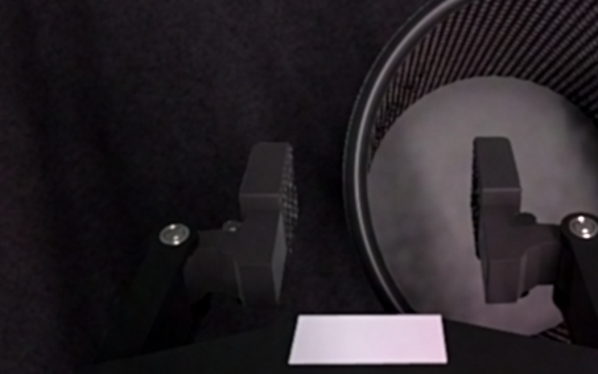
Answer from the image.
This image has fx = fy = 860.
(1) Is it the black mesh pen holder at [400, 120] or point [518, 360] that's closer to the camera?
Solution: Point [518, 360], it seems.
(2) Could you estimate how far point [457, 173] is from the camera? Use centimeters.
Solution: Roughly 25.5 cm from the viewpoint.
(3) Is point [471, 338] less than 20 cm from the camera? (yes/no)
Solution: Yes.
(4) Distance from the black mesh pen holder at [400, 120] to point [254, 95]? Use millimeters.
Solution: It's about 47 mm.
